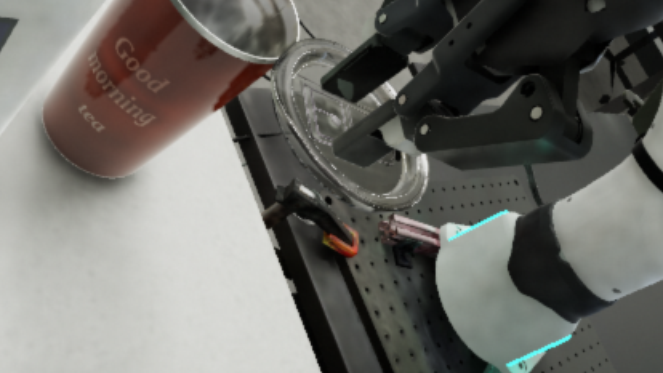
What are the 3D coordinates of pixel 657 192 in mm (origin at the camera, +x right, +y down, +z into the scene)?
(287, 6, 668)

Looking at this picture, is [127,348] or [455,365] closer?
[127,348]

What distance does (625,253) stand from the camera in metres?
0.690

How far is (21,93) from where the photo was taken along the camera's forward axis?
1.013 ft

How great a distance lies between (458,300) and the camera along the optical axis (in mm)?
786

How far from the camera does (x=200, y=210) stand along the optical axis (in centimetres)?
50.0

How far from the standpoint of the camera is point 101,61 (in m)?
0.394

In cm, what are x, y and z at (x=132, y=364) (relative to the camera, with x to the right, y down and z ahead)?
(-10.8, 9.6, 41.1)

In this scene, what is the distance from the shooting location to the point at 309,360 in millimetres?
503

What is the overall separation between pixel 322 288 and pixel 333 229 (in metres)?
0.060

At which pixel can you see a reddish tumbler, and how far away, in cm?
(226, 2), 43.6 cm

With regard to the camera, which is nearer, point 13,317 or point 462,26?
point 462,26

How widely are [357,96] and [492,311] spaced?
48.0 centimetres

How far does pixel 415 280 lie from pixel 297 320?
34.4 cm

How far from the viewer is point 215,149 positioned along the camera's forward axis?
538 millimetres

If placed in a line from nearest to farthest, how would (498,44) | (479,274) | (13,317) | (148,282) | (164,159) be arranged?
1. (498,44)
2. (13,317)
3. (148,282)
4. (164,159)
5. (479,274)

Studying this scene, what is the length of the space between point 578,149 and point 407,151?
0.237 ft

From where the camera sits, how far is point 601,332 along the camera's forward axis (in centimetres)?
111.5
